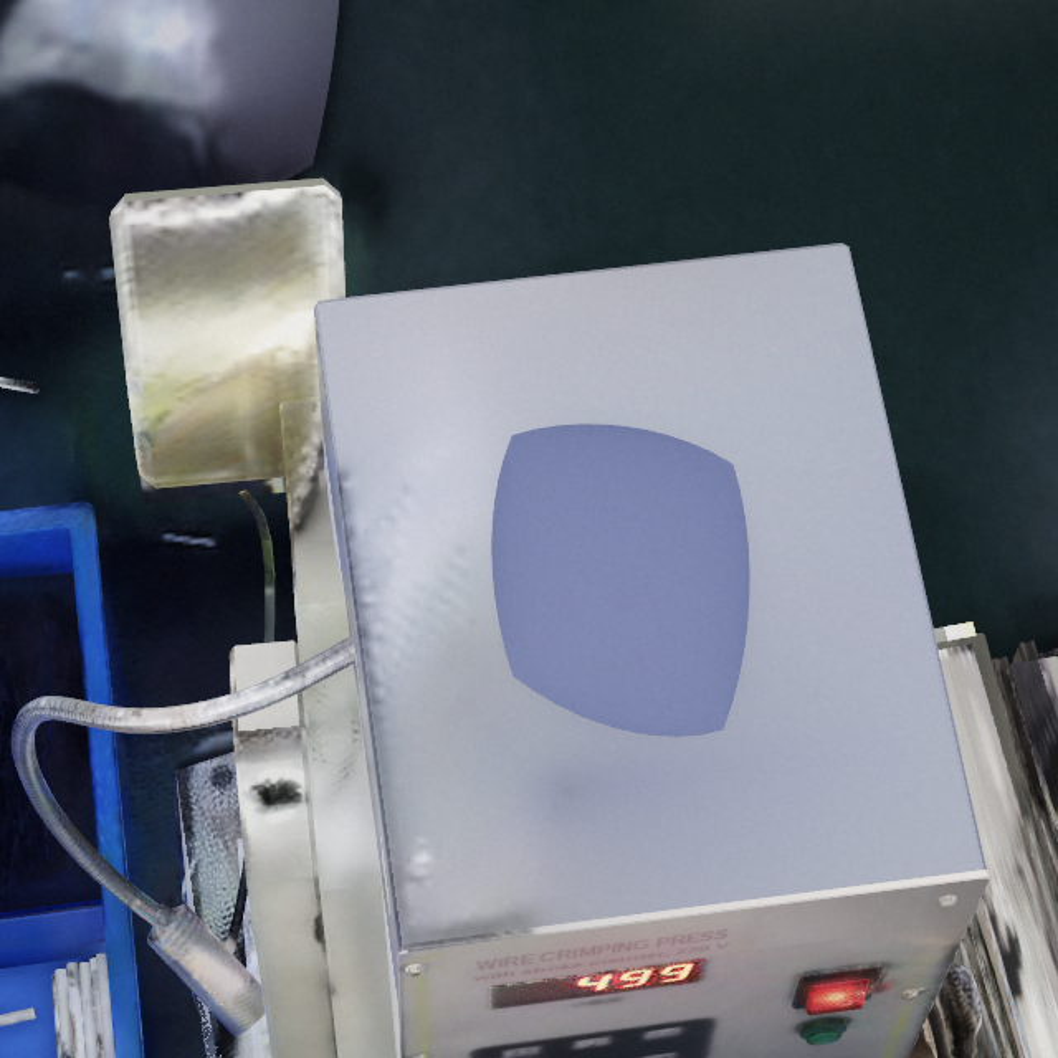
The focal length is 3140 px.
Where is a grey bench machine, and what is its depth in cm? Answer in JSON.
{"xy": [840, 787], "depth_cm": 95.9}
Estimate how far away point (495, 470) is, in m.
1.005
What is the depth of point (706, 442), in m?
1.011
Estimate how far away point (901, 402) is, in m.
1.525
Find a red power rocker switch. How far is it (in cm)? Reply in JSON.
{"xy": [855, 996], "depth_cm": 101.9}
